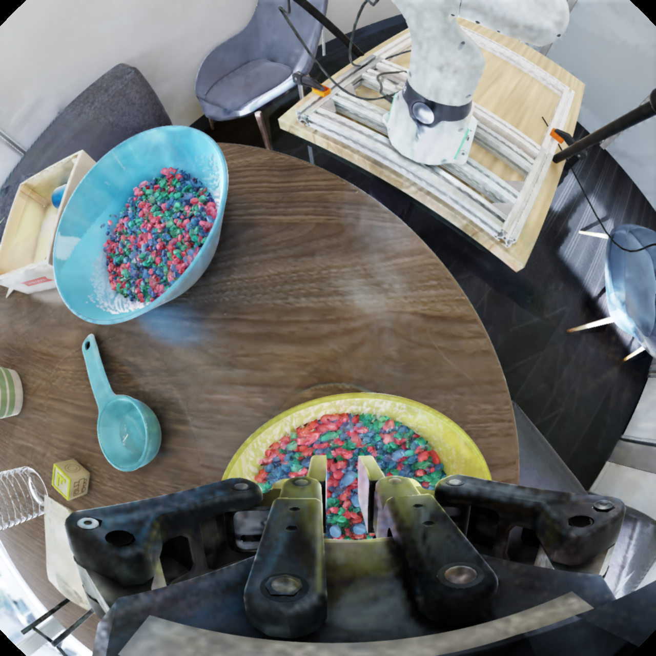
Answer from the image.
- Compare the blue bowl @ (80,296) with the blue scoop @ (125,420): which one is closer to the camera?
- the blue bowl
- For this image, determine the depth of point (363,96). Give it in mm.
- 572 millimetres
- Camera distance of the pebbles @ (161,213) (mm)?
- 238 millimetres
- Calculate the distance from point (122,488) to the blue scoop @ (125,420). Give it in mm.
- 74 millimetres
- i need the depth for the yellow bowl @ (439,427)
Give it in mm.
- 168 millimetres
